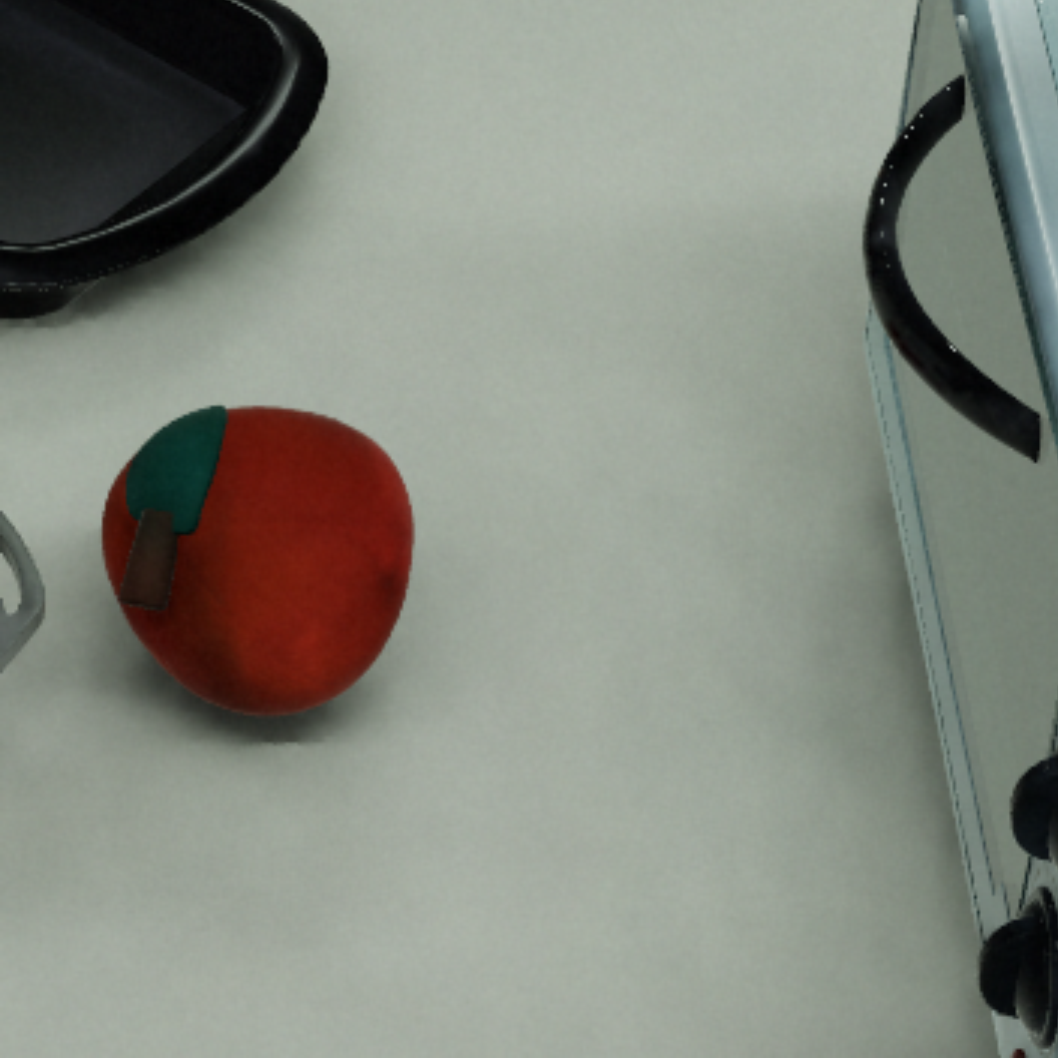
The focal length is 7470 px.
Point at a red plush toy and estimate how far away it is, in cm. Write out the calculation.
Pixel: (296, 599)
Opposite edges: (258, 406), (258, 714)
Size in the image = 714 − 406 = 308 px
Physical size ≈ 7.9 cm
Distance from the camera = focal length × physical size ÷ size in the image = 7470 × 7.9 ÷ 308 = 191.6 cm
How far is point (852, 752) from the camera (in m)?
1.98
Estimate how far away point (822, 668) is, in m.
2.00
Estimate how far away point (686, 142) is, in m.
2.16
